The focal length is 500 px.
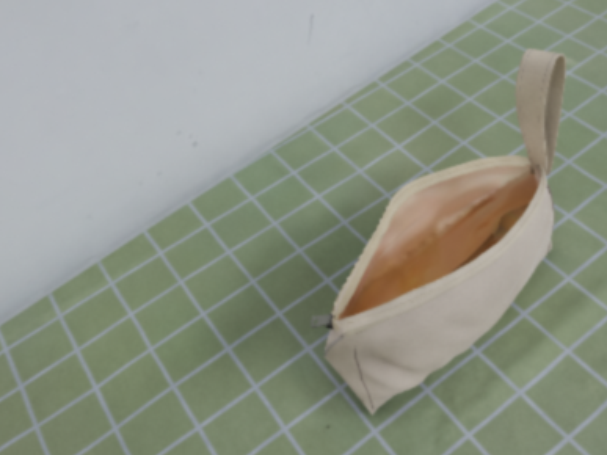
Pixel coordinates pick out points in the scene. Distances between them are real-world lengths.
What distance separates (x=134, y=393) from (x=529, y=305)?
0.996 ft

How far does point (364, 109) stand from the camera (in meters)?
0.531

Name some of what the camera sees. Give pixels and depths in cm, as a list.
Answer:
- beige pencil case (428, 273): 37.5 cm

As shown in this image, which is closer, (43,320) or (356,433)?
(356,433)

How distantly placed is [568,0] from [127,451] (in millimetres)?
645

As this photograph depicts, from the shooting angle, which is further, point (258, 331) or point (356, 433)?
point (258, 331)

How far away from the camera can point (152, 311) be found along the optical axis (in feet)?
1.358

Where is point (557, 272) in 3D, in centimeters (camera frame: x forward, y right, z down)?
(37.9, 19.7, 3.6)

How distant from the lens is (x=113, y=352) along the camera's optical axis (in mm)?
395

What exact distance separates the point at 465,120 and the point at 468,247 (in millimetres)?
166

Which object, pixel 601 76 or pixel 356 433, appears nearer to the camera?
pixel 356 433

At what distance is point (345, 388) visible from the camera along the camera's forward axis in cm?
34.7

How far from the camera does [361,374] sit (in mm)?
293

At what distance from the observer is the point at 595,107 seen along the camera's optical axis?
0.484 m

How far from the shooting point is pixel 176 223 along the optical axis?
18.55 inches

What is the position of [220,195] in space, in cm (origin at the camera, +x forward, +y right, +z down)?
(48.5, -7.8, -2.7)

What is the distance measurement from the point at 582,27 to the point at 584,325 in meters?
0.370

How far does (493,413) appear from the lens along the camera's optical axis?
12.59 inches
